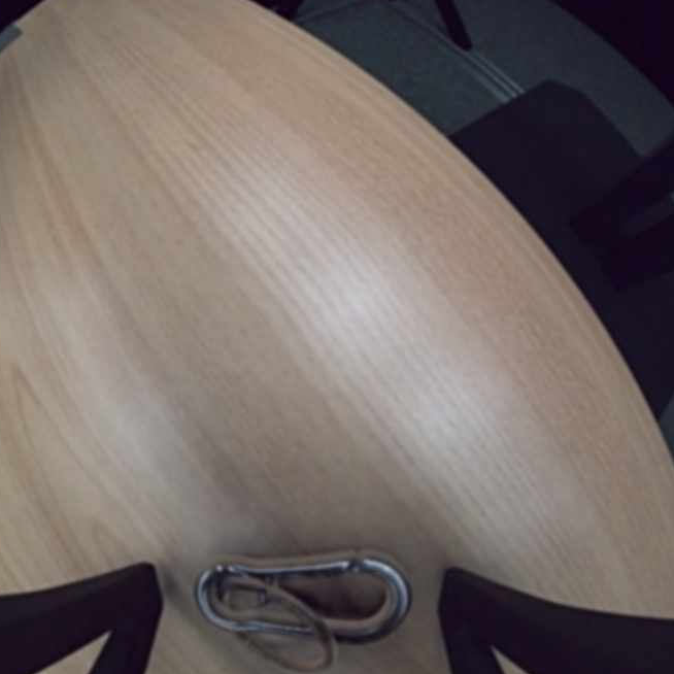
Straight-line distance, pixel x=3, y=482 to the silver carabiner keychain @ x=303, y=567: 9.1 cm.
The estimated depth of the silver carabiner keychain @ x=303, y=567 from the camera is 6.6 cm.
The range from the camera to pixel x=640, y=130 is 84.9 cm.
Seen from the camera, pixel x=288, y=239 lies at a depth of 8.2 cm.
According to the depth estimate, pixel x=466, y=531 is 7.4 cm from the camera.
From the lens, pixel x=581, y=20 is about 93.1 cm away.
